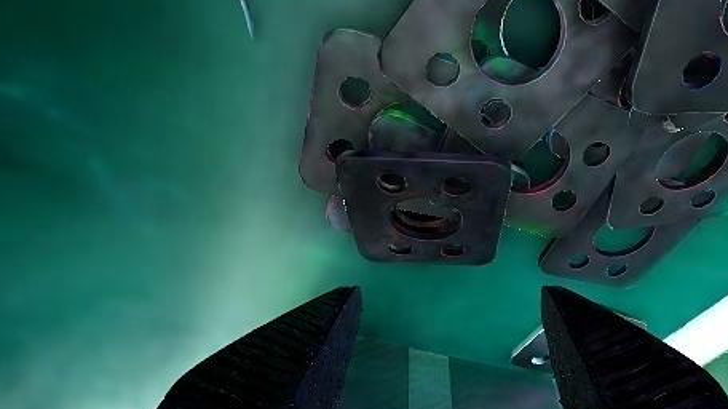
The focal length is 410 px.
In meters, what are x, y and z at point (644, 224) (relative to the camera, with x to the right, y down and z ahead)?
(0.107, 0.008, 0.137)

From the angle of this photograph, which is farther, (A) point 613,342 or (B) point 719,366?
(B) point 719,366

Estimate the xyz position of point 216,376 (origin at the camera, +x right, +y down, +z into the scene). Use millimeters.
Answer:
(-30, 38, 102)

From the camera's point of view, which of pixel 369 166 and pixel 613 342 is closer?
pixel 613 342

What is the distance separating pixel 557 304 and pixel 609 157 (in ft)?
0.17

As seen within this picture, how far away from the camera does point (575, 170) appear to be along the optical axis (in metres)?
0.12

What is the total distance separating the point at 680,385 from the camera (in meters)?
0.07

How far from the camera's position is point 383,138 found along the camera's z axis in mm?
128

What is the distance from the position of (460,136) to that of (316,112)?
1.61 inches

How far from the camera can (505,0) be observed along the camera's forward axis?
9.8 centimetres

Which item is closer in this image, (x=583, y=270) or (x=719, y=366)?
(x=583, y=270)

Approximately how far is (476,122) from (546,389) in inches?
7.04

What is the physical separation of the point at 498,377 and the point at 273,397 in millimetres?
159

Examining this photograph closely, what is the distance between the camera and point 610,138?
11.4 cm

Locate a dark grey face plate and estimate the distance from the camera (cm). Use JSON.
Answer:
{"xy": [580, 50], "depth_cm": 9.7}

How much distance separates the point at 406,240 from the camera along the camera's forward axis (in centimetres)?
14.7

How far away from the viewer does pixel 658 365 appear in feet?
0.26

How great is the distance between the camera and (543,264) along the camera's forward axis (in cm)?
15.8
